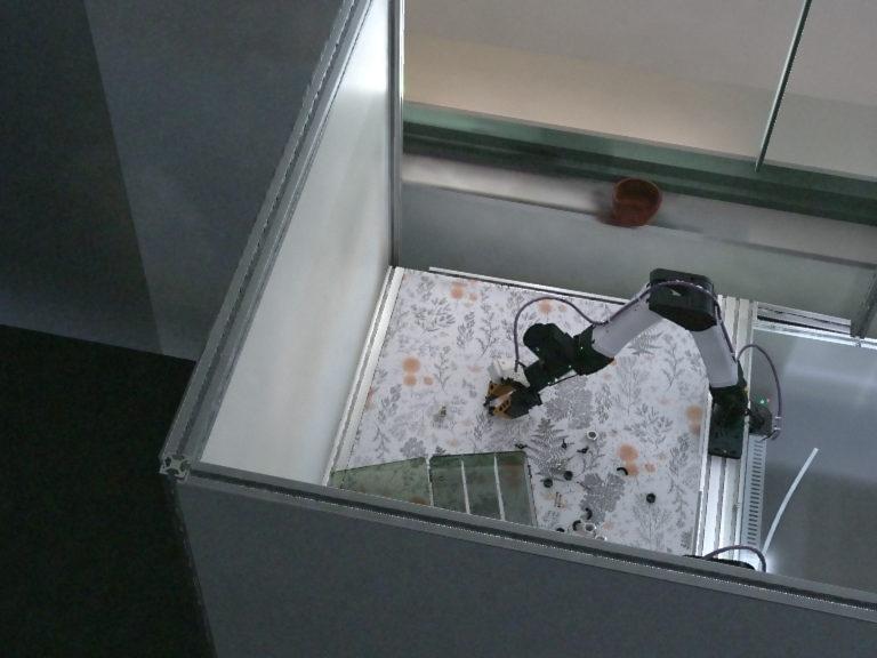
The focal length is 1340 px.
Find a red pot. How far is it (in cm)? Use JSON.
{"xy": [629, 206], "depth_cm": 305.9}
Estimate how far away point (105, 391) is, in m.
3.778
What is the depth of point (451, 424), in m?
2.789
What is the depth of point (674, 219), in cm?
304.8
